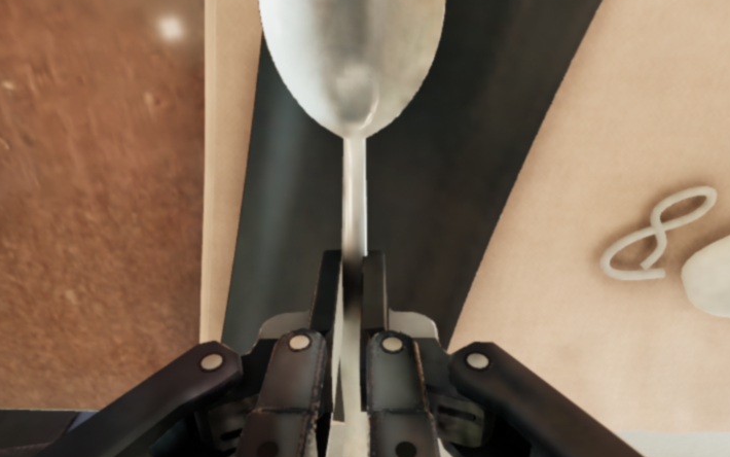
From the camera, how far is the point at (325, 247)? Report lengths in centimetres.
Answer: It's roughly 21.6 centimetres from the lens.
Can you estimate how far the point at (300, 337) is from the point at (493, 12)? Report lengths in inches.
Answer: About 5.0 inches.
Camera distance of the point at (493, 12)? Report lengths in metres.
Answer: Roughly 0.164 metres.
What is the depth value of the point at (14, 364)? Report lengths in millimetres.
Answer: Roughly 274 millimetres.
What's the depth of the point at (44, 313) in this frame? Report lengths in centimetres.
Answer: Looks like 25.5 centimetres.
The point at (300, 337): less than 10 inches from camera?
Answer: yes
